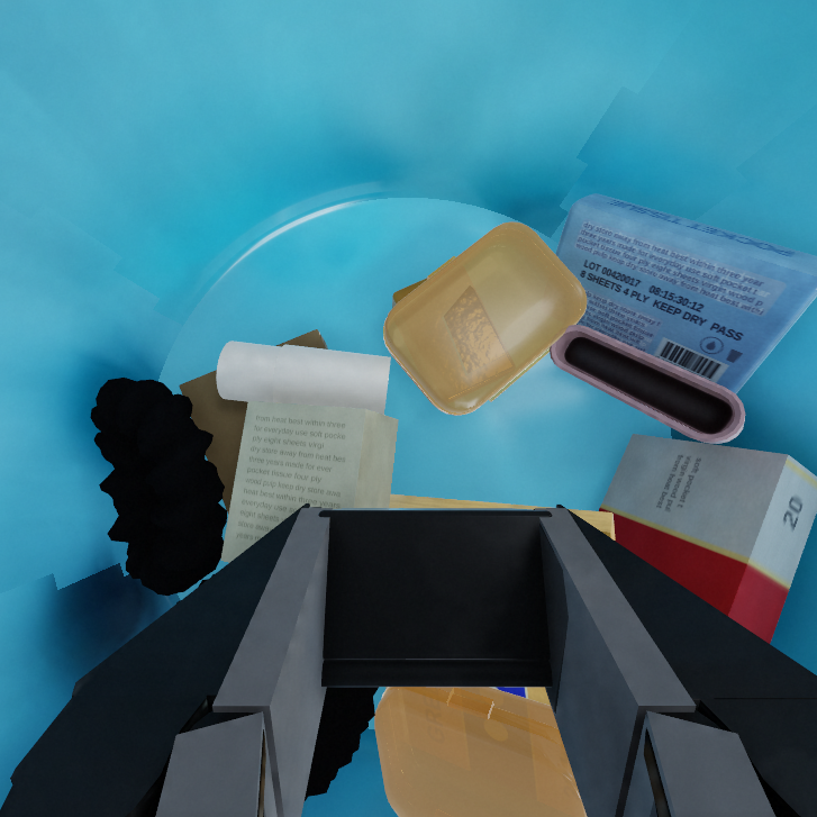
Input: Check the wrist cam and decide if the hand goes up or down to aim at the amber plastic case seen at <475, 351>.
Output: up
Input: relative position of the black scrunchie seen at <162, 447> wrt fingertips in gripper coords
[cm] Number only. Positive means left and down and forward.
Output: [+8.2, -0.4, +4.7]
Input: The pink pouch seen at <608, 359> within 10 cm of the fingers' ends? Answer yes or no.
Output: yes
